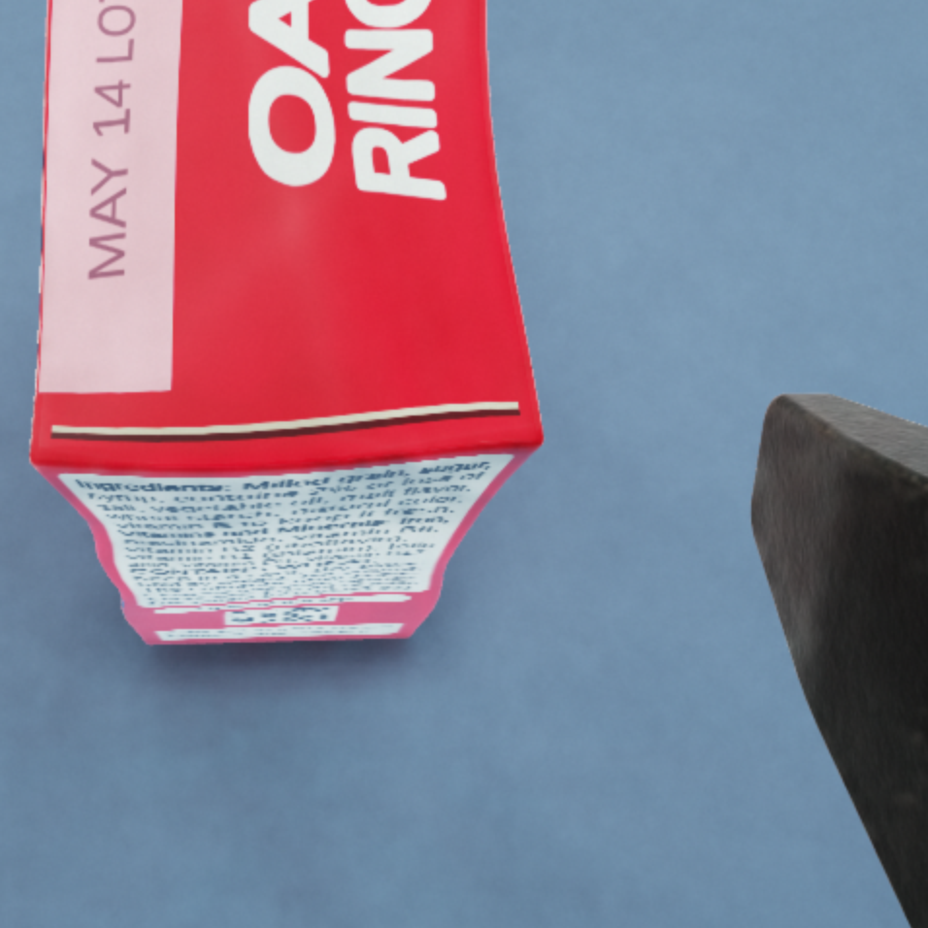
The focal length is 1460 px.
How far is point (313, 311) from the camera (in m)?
0.110
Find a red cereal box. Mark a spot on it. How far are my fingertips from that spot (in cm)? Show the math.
Where the fingertips would meet: pixel (259, 481), depth ≈ 10.3 cm
Red cereal box: pixel (362, 418), depth ≈ 10.7 cm
Forward = object depth - fingertip depth = 10.7 - 10.3 = 0.4 cm
Right of the fingertips ≈ 0.8 cm
Down from the fingertips ≈ -0.4 cm
Straight-line distance = sqrt(forward^2 + right^2 + down^2) = sqrt(0.4^2 + 0.8^2 + (-0.4)^2) = 1.0 cm
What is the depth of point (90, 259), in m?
0.112
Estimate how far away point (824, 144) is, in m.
0.251
